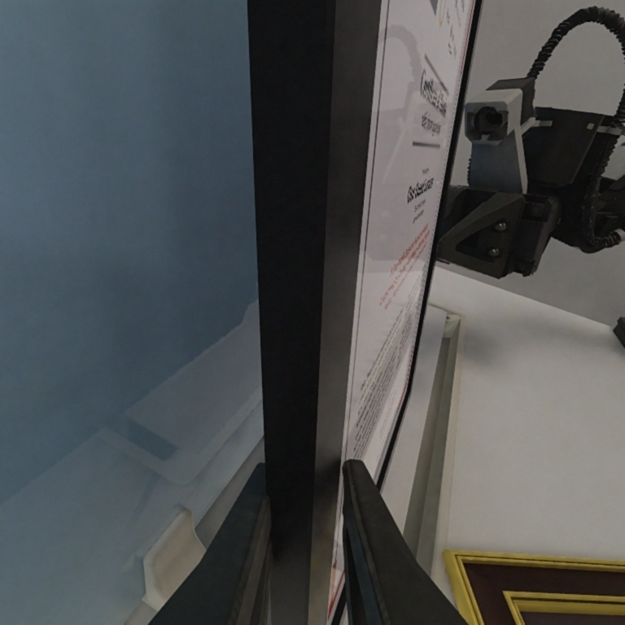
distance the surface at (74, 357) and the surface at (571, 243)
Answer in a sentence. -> From the surface at (74, 357) to the surface at (571, 243) it is 17 inches.
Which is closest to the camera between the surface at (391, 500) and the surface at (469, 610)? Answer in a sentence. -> Out of the surface at (391, 500) and the surface at (469, 610), closest to the camera is the surface at (469, 610).
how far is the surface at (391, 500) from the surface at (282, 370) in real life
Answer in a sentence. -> A straight line from the surface at (282, 370) to the surface at (391, 500) would be 10 inches long.
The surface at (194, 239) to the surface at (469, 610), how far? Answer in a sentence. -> The straight-line distance between the surface at (194, 239) and the surface at (469, 610) is 11 inches.
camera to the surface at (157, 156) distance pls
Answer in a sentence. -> The surface at (157, 156) appears at a camera distance of 4 inches.
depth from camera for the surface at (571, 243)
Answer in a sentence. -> The distance between the lens and the surface at (571, 243) is 14 inches.
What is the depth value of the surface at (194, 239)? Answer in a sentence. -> The range from the camera to the surface at (194, 239) is 5 inches.
